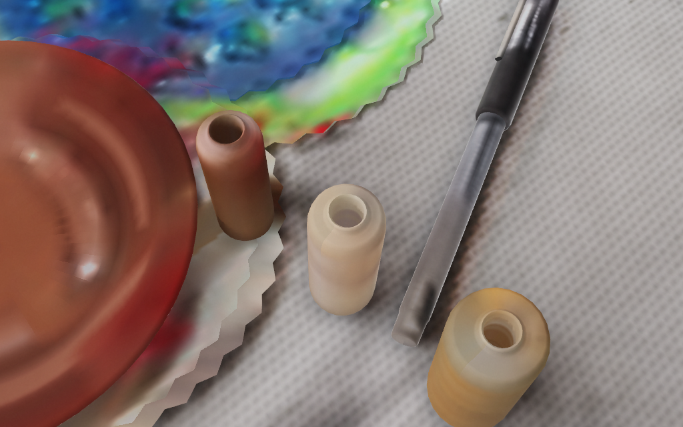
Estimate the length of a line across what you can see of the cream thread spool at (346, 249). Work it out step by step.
Physical size ≈ 2.0 cm
Edge pixels: (307, 249), (382, 249)
Size in pixels = 382 − 307 = 75 px
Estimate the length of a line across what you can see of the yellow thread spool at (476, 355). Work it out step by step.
Physical size ≈ 2.5 cm
Edge pixels: (439, 342), (536, 377)
Size in pixels = √((536 − 439)² + (377 − 342)²) = 103 px
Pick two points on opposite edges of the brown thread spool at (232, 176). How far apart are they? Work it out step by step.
Physical size ≈ 1.8 cm
Edge pixels: (206, 184), (267, 166)
Size in pixels = √((267 − 206)² + (184 − 166)²) = 64 px
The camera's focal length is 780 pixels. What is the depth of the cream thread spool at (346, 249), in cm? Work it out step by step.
Depth = focal length × physical size ÷ size in pixels = 780 × 2.0 ÷ 75 = 20.8 cm
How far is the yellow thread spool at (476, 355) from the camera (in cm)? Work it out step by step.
Depth = focal length × physical size ÷ size in pixels = 780 × 2.5 ÷ 103 = 18.9 cm
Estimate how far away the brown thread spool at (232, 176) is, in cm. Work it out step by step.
Depth = focal length × physical size ÷ size in pixels = 780 × 1.8 ÷ 64 = 21.9 cm
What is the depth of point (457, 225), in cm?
25.1
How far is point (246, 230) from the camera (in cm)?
24.6
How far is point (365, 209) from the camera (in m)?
0.199
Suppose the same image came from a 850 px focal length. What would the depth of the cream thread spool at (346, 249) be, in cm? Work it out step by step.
Depth = focal length × physical size ÷ size in pixels = 850 × 2.0 ÷ 75 = 22.7 cm
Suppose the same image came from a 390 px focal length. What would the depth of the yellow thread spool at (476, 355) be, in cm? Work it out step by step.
Depth = focal length × physical size ÷ size in pixels = 390 × 2.5 ÷ 103 = 9.5 cm
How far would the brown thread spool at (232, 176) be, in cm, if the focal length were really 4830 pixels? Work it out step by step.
Depth = focal length × physical size ÷ size in pixels = 4830 × 1.8 ÷ 64 = 135.8 cm
